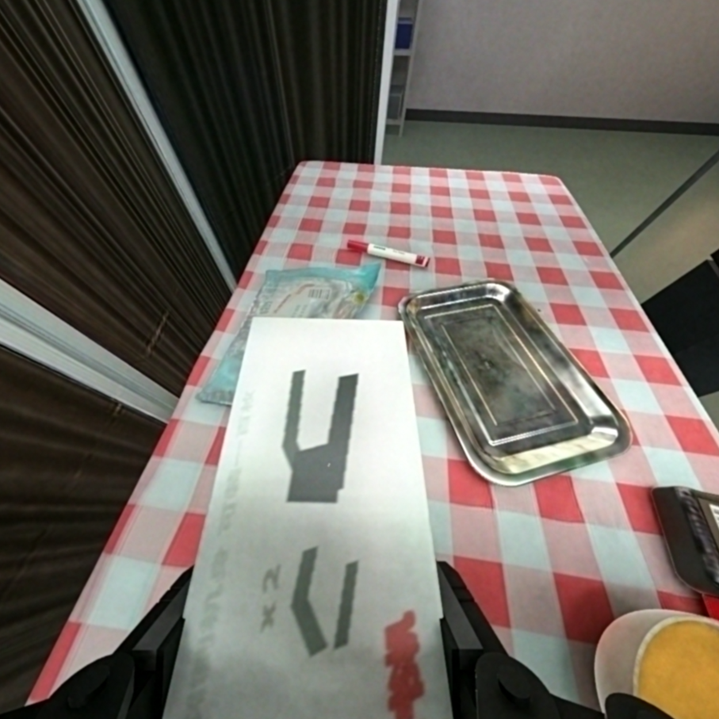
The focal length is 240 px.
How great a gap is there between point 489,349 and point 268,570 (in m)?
0.331

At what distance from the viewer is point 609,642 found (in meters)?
0.161

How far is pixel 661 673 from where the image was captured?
5.89 inches

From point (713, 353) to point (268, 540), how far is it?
70.8 centimetres

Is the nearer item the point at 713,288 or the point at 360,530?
the point at 360,530

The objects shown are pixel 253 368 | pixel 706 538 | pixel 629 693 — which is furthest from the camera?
pixel 706 538

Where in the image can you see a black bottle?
(713, 525)

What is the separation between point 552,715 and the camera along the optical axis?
0.039 metres

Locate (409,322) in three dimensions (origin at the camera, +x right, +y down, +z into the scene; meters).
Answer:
(0.060, -0.046, 0.321)

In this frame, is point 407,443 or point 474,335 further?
point 474,335

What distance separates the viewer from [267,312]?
28.8 cm

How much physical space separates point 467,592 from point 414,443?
0.043m

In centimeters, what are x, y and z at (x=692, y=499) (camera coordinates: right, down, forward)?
(27.8, 12.1, 21.9)

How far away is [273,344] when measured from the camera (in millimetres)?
93

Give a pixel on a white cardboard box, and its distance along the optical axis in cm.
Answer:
[281,603], 5.4 cm

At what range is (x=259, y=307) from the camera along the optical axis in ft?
0.973

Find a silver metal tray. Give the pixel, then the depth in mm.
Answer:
(505,350), 324 mm

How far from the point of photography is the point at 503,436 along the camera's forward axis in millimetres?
262

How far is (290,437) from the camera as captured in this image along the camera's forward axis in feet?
0.244
